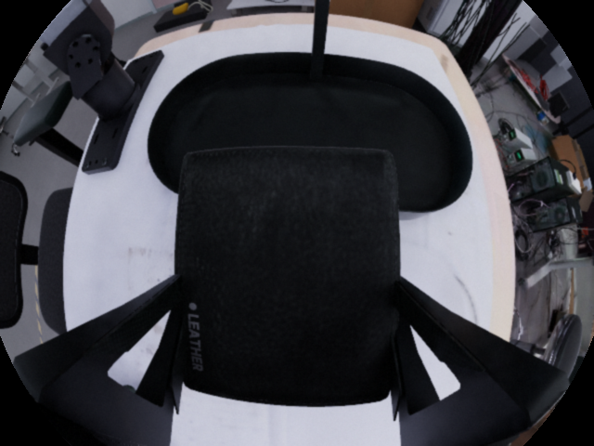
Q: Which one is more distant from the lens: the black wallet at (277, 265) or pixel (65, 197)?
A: It would be pixel (65, 197).
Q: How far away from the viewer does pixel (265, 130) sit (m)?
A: I'd estimate 0.18 metres.
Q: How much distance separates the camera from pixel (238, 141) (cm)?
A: Estimated at 18 centimetres.
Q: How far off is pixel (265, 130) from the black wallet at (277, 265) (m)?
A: Looks like 0.14 metres.
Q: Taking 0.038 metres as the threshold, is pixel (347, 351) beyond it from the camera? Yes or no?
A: yes
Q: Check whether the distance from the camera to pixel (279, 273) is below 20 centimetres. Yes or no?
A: yes
